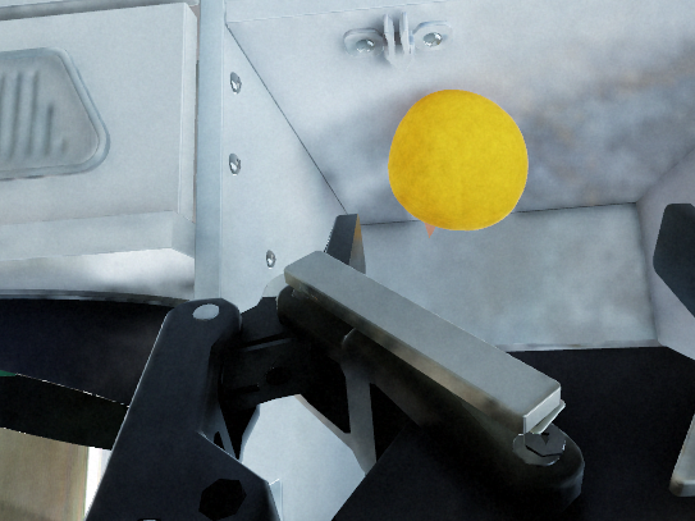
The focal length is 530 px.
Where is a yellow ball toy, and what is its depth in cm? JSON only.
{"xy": [447, 133], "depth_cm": 22.3}
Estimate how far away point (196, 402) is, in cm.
8.1
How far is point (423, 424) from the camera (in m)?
0.077
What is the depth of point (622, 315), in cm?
42.8
